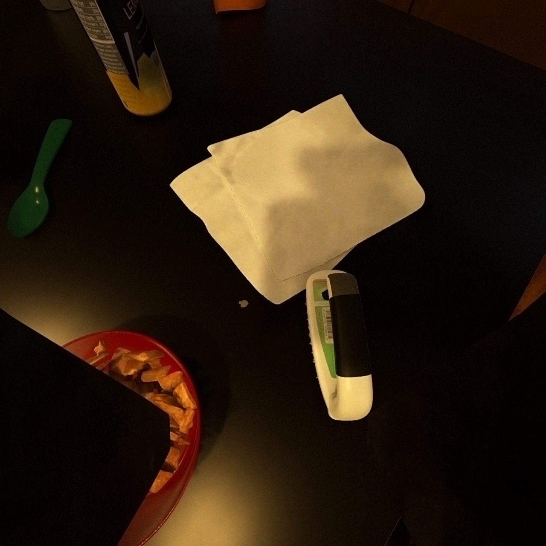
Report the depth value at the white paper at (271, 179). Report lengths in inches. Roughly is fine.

11 inches

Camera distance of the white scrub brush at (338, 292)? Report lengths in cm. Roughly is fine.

17 centimeters

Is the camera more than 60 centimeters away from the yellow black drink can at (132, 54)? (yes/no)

no

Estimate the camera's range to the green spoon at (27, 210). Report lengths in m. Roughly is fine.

0.27 meters

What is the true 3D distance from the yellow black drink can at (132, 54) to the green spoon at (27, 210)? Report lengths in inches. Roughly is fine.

7 inches

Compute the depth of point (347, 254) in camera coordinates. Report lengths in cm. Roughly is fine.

26 centimeters

